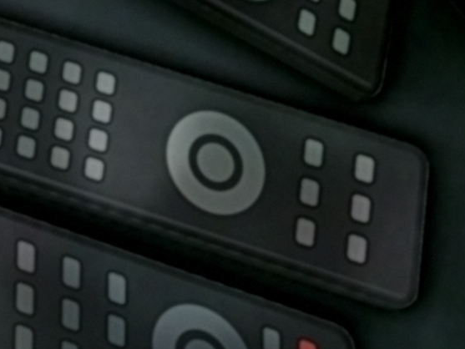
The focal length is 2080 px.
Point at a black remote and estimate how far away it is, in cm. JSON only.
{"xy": [239, 199], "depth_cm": 61.9}
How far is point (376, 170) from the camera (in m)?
0.619
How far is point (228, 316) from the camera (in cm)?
61.8
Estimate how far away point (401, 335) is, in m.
0.636
